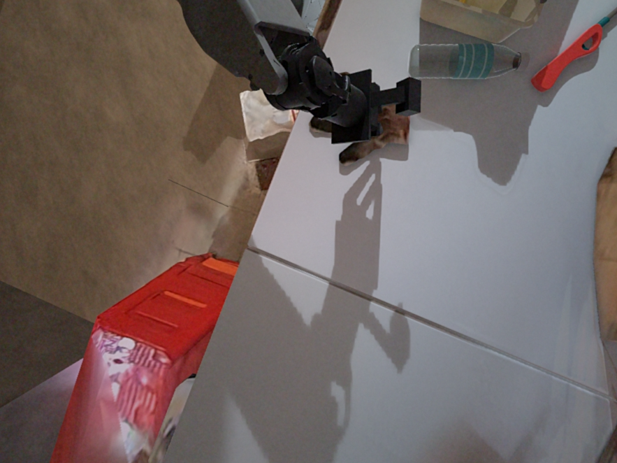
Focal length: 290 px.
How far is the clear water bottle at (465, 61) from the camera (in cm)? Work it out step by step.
Actual size ≈ 19.1 cm
Edge pixels: (408, 61), (520, 61)
Apparent size = 520 − 408 = 112 px
Depth = focal length × actual size ÷ apparent size = 290 × 19.1 ÷ 112 = 49.5 cm
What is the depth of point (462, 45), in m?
0.493
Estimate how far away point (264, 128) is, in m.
1.241
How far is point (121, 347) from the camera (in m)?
0.741
